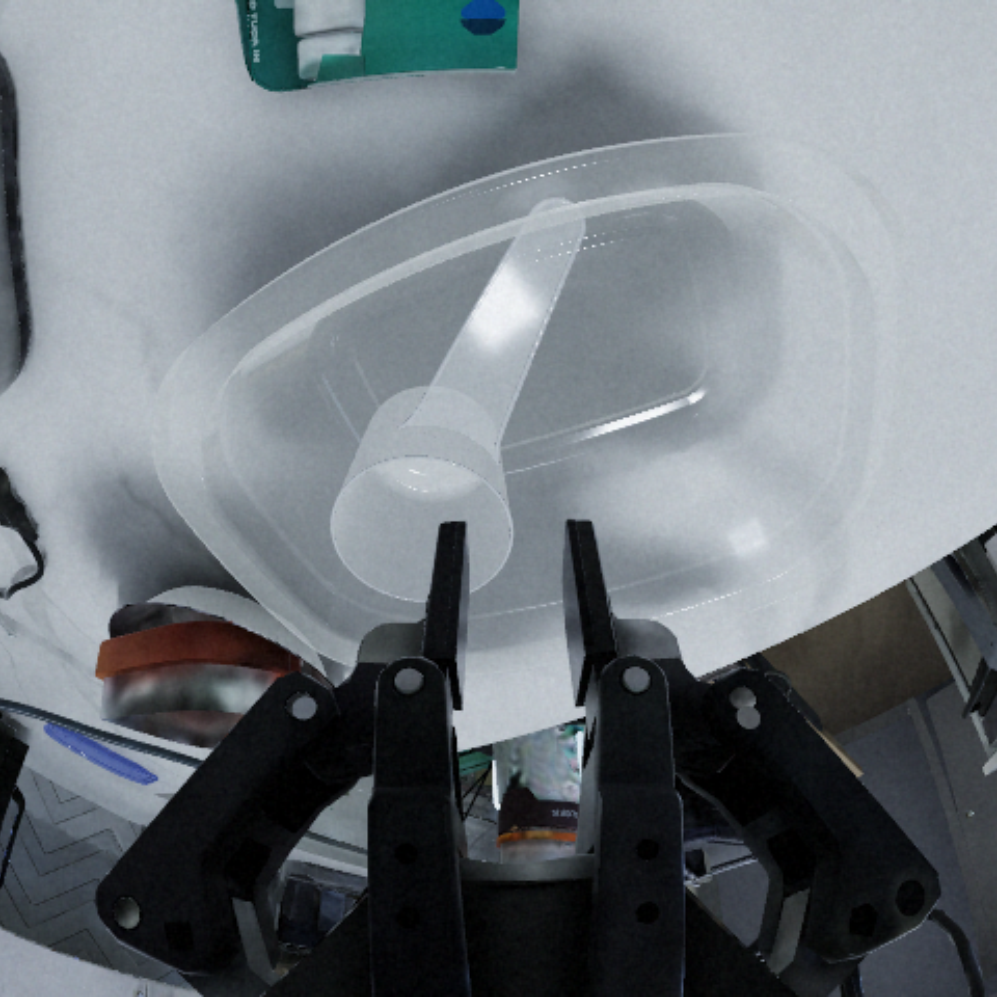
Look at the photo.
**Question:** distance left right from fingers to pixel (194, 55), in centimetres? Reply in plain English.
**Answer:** Lining my fingers up with pixel (194, 55) takes a sideways move of 8.5 cm left.

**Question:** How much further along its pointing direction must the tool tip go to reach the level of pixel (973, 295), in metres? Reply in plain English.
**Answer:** Looking down the gripper's axis, the fingertips are behind pixel (973, 295) by 0.053 m.

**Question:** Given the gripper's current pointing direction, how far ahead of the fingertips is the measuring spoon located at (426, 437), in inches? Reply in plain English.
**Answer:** The approach depth from the fingertips to the measuring spoon located at (426, 437) is about 0.6 in.

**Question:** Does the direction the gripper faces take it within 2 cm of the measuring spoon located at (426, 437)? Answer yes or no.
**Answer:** no

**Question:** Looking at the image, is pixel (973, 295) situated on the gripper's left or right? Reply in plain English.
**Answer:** To bring the tool in line with pixel (973, 295), nudge it right.

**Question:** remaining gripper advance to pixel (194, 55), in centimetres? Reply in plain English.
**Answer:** In the pointing direction, the distance still to close between the jaws and pixel (194, 55) is 5.1 cm.

